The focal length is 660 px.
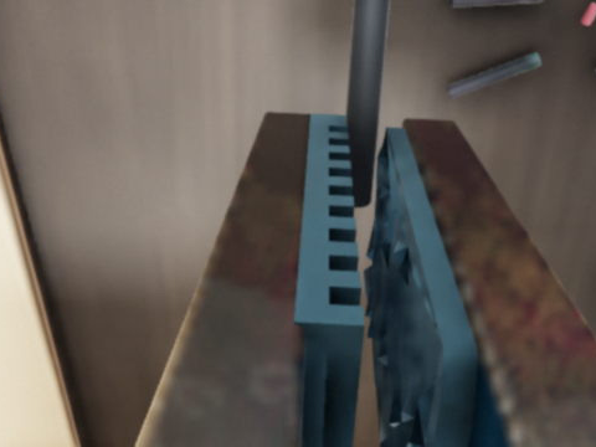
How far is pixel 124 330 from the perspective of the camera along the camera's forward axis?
21.0 cm

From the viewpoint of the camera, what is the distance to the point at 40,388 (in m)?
0.209

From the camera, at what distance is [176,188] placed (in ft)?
0.615

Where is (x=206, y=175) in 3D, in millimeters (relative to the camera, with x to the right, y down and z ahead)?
(-26, -13, 185)

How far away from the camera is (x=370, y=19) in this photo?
0.212ft

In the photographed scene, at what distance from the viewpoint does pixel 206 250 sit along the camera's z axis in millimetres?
196

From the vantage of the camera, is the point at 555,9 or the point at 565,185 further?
the point at 565,185

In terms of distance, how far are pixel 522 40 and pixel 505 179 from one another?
3.8cm

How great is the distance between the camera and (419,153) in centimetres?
6.4

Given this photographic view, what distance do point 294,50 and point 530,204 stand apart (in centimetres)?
7.8

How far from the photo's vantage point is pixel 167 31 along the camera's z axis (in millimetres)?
169

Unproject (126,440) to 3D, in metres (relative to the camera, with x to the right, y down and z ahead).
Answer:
(-0.060, 0.076, 0.231)

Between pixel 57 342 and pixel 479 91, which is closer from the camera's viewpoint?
pixel 479 91

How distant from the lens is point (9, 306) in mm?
196

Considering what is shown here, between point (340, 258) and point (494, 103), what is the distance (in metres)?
0.141

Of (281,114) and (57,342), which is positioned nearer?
(281,114)

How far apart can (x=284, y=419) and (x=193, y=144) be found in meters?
0.157
